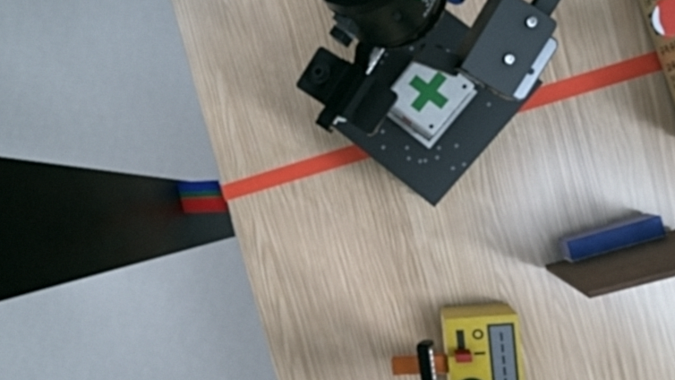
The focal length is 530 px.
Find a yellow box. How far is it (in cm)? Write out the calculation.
Position in the image: (493, 358)
Endpoints: (448, 363), (521, 357)
Span in pixels = √((521 - 448)² + (363 - 357)²) = 73 px
Real span ≈ 7.0 cm
Distance from the camera = focal length × real span / span in pixels = 530 × 7.0 / 73 = 50.8 cm
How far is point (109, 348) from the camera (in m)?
1.567
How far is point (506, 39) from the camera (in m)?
0.270
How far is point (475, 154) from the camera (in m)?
0.442
